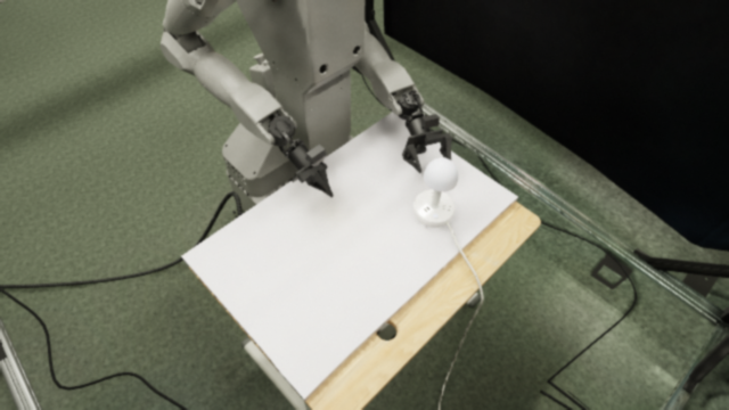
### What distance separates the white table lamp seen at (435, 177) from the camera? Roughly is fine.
around 1.2m

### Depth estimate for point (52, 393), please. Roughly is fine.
around 1.6m

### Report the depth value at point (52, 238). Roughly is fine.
around 2.0m

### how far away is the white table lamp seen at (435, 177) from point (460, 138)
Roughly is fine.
around 1.2m

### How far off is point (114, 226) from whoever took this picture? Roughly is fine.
around 2.0m

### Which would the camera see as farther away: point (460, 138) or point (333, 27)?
point (460, 138)

